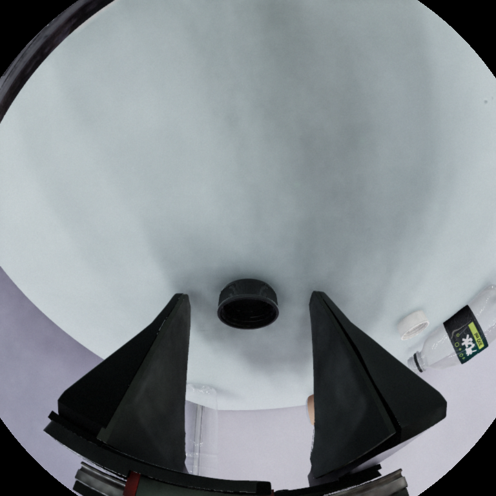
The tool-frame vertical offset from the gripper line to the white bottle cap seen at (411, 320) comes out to 3.2 cm down.
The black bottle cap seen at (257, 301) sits 1.0 cm from the gripper's fingertips.
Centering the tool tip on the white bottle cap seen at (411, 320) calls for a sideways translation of 13.5 cm right.
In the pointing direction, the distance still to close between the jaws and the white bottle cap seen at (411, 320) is 1.6 cm.
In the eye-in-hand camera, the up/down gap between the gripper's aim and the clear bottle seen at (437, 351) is 9.6 cm down.
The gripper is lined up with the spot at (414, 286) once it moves 11.5 cm right and 0.5 cm up.
